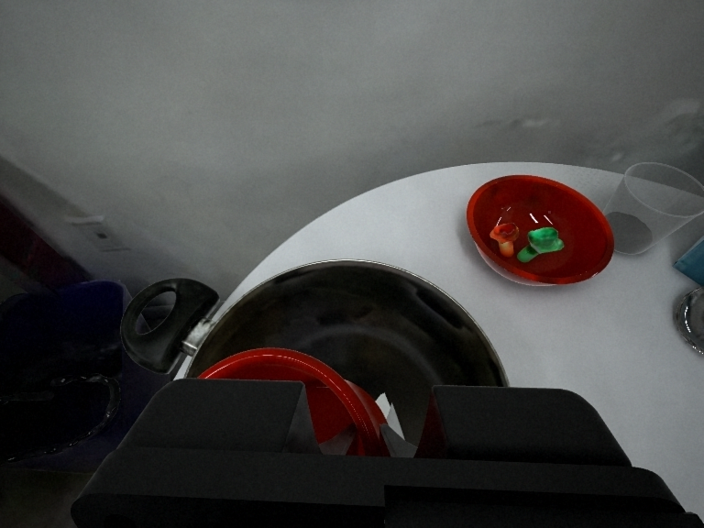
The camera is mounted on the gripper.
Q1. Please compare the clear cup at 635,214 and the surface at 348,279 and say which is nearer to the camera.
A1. surface at 348,279

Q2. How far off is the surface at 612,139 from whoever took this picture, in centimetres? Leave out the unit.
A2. 80.1

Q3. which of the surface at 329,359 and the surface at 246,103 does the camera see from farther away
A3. surface at 246,103

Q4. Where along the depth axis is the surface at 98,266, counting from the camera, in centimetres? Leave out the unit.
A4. 101.4

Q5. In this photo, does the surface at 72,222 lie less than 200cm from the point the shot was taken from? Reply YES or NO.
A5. YES

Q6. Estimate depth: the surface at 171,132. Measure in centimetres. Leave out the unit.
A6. 69.5

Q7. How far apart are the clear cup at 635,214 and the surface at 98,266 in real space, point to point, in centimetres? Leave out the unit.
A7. 118.3

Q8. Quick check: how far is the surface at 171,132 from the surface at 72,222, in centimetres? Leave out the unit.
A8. 39.1

